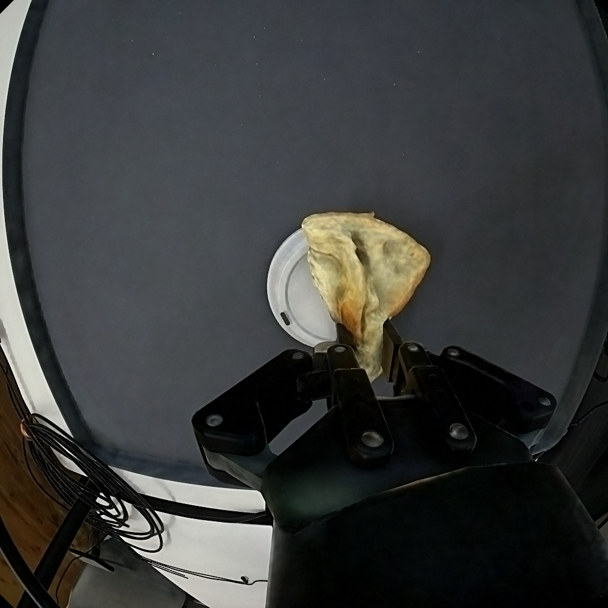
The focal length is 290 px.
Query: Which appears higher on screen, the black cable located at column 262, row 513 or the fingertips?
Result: In the picture, the fingertips appear higher than the black cable located at column 262, row 513.
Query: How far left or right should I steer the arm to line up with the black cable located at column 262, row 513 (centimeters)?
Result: From here, 8.8 cm left.
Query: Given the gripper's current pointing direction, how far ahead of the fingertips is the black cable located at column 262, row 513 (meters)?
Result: 0.033 m forward.
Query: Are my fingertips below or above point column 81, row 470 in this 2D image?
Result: The fingertips appear above point column 81, row 470 in the 2D image.
